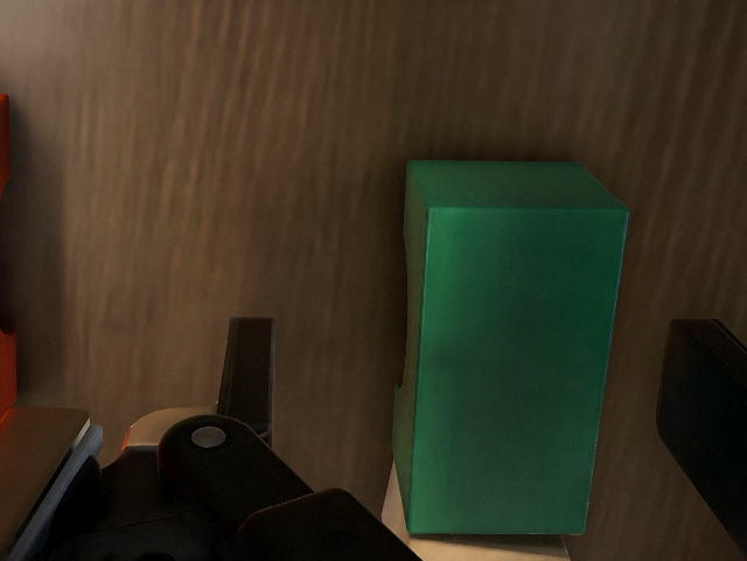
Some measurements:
need to line up on point column 653, row 136, how much each way
Give it in mm. right: 35 mm, up: 34 mm
To center the gripper on point column 188, row 71, go left or right? left
Estimate how much forward motion is left before the fingertips draw level with point column 653, row 136. Give it in mm. around 18 mm
depth from camera for point column 188, row 71
Give it in mm. around 170 mm
